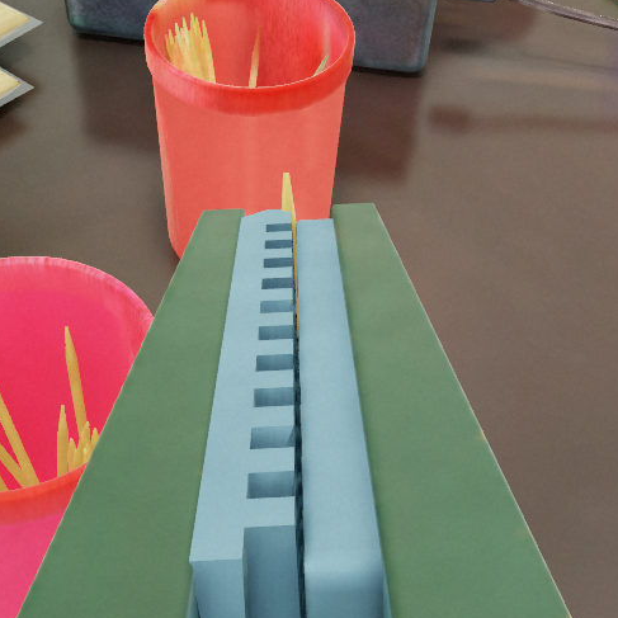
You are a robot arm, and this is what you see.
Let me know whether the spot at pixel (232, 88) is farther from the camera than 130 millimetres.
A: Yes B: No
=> A: Yes
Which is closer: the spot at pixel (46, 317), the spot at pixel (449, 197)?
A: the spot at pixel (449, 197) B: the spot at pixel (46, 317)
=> B: the spot at pixel (46, 317)
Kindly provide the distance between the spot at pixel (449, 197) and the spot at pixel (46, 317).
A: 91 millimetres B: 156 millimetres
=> B: 156 millimetres
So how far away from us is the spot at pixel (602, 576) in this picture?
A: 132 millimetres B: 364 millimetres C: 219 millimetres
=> C: 219 millimetres
